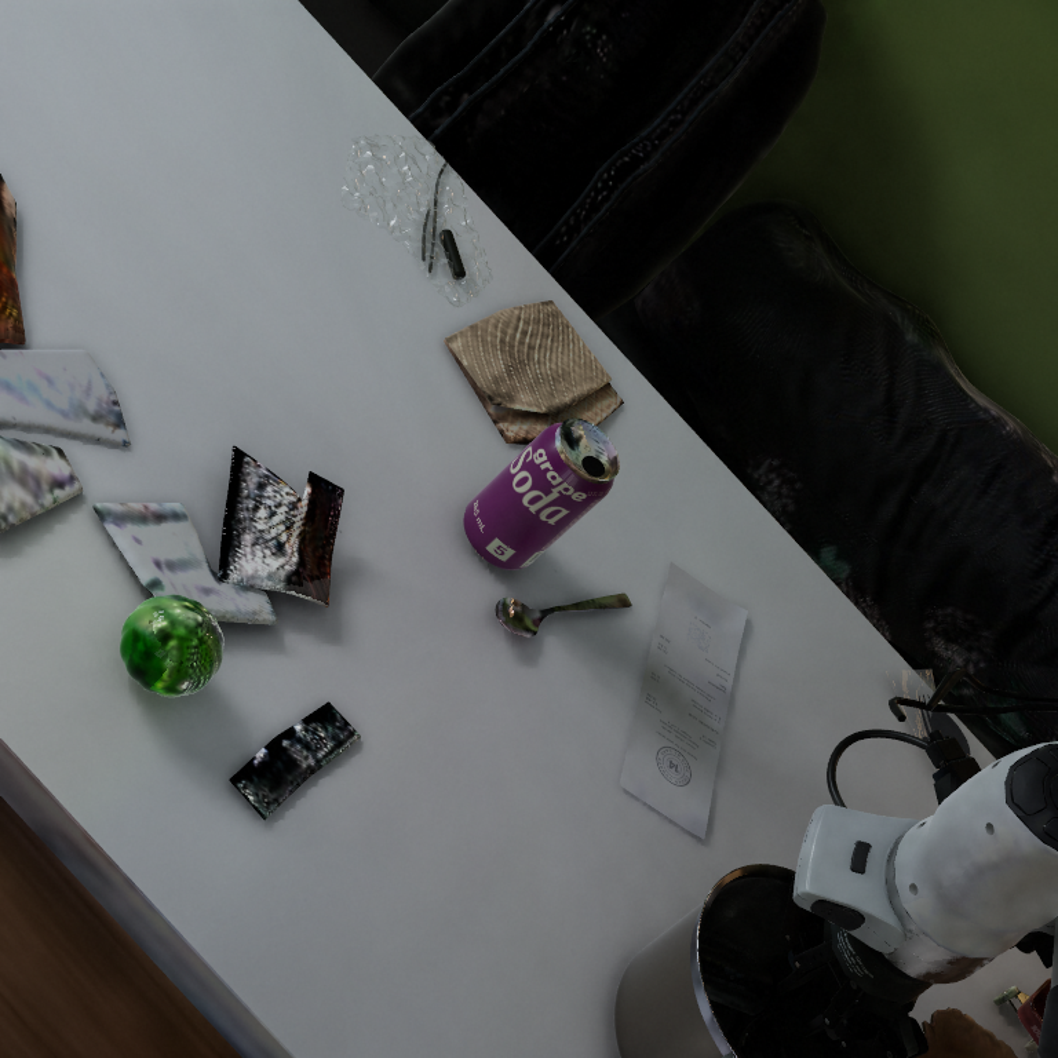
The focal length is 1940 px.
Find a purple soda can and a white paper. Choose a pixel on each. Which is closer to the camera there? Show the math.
Purple soda can: pixel (559, 453), depth ≈ 138.1 cm
White paper: pixel (692, 637), depth ≈ 154.8 cm
Compare the depths: 138.1 < 154.8
Closer to the camera: purple soda can
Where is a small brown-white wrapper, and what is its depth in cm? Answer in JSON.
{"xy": [274, 548], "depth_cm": 130.3}
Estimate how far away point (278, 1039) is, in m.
1.12
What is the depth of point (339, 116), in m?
1.66
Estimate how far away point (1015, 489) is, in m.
2.06
